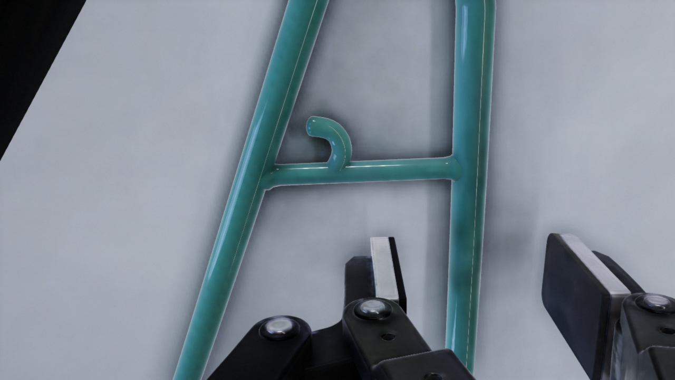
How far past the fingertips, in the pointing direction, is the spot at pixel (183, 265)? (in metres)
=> roughly 0.006 metres
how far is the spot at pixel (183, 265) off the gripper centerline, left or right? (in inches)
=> 3.2 inches left
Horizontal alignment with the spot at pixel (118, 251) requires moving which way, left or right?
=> left
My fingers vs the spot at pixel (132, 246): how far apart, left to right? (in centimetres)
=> 9.4 centimetres left
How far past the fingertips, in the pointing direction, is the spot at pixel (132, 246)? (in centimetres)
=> roughly 0.5 centimetres
